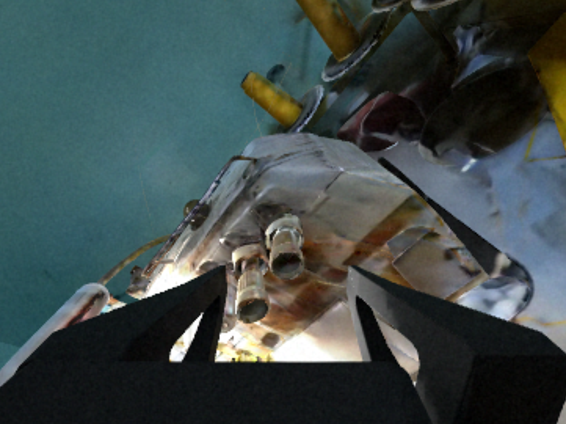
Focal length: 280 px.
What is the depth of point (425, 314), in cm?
6.6
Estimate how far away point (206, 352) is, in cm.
10.2
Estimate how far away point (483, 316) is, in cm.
6.4
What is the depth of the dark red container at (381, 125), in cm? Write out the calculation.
Physical size ≈ 7.8 cm
Edges: (366, 103), (394, 145)
Size in pixels = sqrt((394 - 366)^2 + (145 - 103)^2) = 50 px
Depth = focal length * physical size / size in pixels = 280 * 7.8 / 50 = 43.7 cm
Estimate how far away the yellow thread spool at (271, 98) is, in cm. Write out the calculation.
Physical size ≈ 9.5 cm
Edges: (244, 78), (296, 117)
Size in pixels = sqrt((296 - 244)^2 + (117 - 78)^2) = 65 px
Depth = focal length * physical size / size in pixels = 280 * 9.5 / 65 = 40.9 cm
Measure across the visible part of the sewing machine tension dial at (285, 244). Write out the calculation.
Physical size ≈ 3.5 cm
Edges: (285, 218), (285, 279)
Size in pixels = 279 - 218 = 61 px
